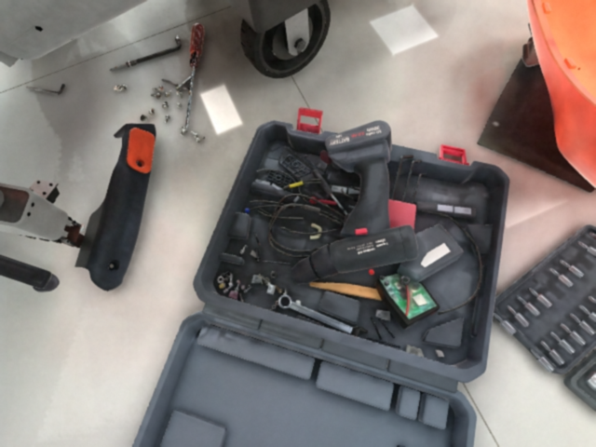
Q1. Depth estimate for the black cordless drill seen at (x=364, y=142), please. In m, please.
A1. 0.527

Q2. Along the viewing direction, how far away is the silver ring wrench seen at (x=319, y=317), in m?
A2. 0.526

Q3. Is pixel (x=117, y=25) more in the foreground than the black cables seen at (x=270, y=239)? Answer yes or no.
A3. No

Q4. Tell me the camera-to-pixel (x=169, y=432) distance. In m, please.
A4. 0.486

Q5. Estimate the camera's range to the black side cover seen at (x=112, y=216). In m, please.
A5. 0.561

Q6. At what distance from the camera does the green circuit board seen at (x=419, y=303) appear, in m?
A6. 0.497

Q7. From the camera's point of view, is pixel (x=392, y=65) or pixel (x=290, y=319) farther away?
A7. pixel (x=392, y=65)

